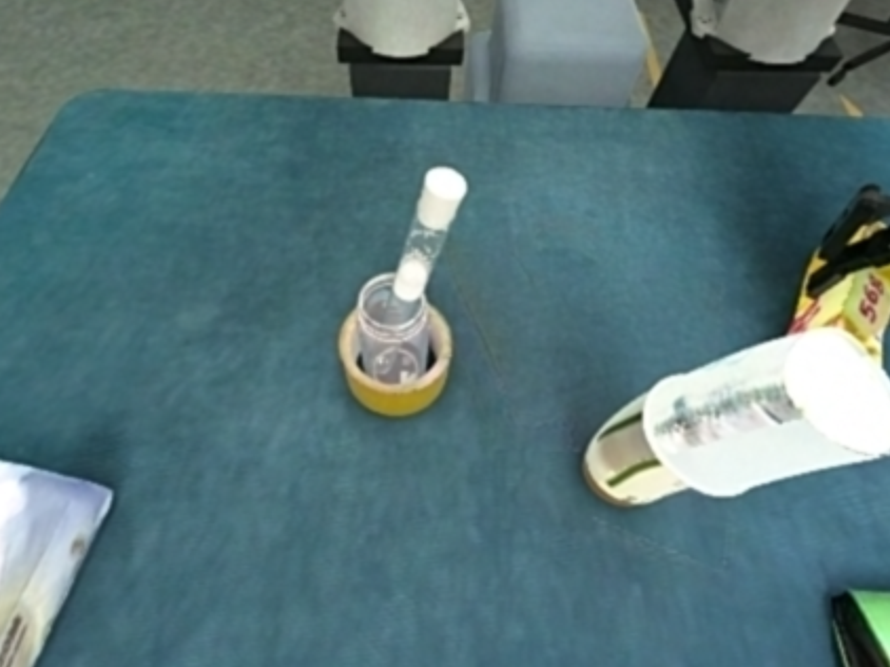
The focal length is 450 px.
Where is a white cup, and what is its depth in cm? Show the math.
Pixel: (720, 421)
Endpoints: (756, 346), (790, 476)
Apparent size = sqrt((790 - 756)**2 + (476 - 346)**2) = 134 px
Real size ~ 6.1 cm
Distance from the camera = focal length * real size / apparent size = 450 * 6.1 / 134 = 20.5 cm
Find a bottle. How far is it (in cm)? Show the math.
Pixel: (608, 473)
Endpoints: (611, 418), (646, 502)
Apparent size = sqrt((646 - 611)**2 + (502 - 418)**2) = 91 px
Real size ~ 6.6 cm
Distance from the camera = focal length * real size / apparent size = 450 * 6.6 / 91 = 32.6 cm
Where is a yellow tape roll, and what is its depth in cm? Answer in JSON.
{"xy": [418, 391], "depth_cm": 35.3}
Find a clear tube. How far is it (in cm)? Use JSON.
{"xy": [416, 267], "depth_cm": 26.3}
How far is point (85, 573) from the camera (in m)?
0.34
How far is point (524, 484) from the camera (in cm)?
36.9
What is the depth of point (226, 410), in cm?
39.6
